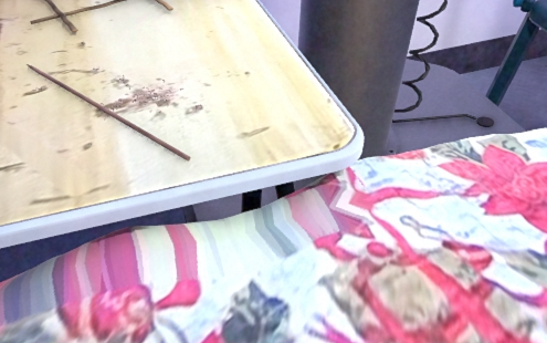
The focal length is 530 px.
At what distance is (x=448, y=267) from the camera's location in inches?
13.80

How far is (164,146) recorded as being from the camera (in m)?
0.389

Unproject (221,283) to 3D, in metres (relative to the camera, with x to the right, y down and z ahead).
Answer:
(-0.036, 0.075, 0.342)

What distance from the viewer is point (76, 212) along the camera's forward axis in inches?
13.16

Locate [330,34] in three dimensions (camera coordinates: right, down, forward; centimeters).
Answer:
(7.1, -17.8, 74.8)

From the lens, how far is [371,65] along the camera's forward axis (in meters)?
0.767

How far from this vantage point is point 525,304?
0.330 m

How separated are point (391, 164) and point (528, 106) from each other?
1.476 metres

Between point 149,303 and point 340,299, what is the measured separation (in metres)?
0.121

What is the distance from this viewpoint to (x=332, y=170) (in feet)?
1.278

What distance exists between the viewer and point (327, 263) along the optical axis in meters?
0.352

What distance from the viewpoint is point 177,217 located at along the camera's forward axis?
4.354ft

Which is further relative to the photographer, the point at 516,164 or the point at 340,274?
the point at 516,164

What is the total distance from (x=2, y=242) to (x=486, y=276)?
311 millimetres

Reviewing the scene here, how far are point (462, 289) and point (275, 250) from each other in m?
0.119
